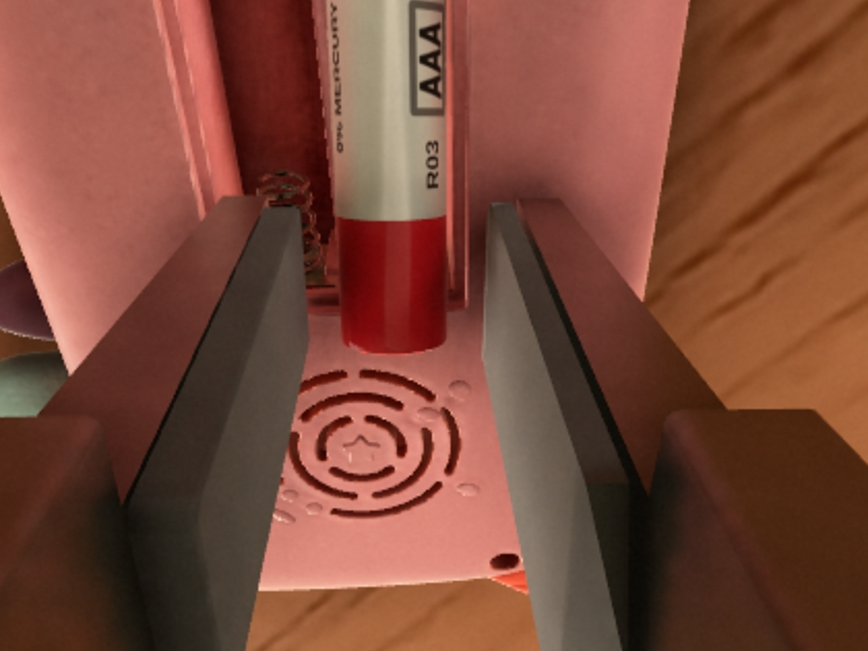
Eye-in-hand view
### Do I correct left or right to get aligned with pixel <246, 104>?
Left

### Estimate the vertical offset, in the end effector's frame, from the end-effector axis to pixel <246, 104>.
1.3 cm up

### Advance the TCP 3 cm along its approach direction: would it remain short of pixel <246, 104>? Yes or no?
No

